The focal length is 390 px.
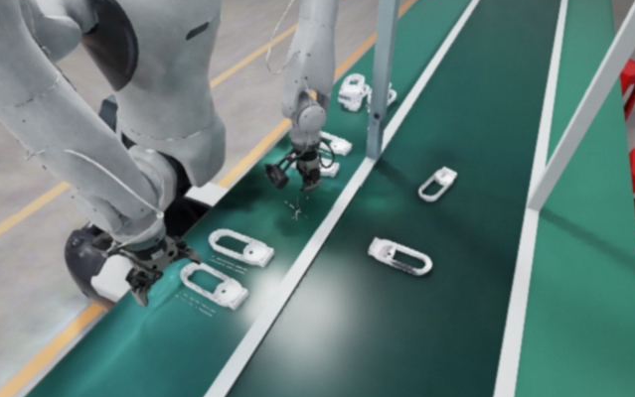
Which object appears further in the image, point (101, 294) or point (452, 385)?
point (101, 294)

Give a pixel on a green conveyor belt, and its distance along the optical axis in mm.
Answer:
[338, 375], 793 mm

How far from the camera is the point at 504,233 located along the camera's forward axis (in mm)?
1054

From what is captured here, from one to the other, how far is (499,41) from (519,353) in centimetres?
180.3

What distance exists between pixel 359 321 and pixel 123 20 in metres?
0.742

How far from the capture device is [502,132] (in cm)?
141.7

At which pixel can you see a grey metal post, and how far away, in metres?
(385, 50), 1.036 metres

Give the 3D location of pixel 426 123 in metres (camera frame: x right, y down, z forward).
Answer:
(0.432, -0.288, 1.460)

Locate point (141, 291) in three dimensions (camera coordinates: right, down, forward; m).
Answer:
(-0.312, 0.173, 0.758)

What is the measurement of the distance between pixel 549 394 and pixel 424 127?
99.6 centimetres

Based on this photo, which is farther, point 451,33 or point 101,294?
point 451,33

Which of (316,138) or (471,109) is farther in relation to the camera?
(471,109)

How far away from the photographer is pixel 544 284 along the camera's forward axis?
0.916m

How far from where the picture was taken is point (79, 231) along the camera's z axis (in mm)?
1579

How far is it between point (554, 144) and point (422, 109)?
0.519 meters

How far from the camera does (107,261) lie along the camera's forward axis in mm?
1468

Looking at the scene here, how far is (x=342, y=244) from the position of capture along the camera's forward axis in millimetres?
1047

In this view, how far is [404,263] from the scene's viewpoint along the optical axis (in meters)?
0.993

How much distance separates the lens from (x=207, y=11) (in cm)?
84.6
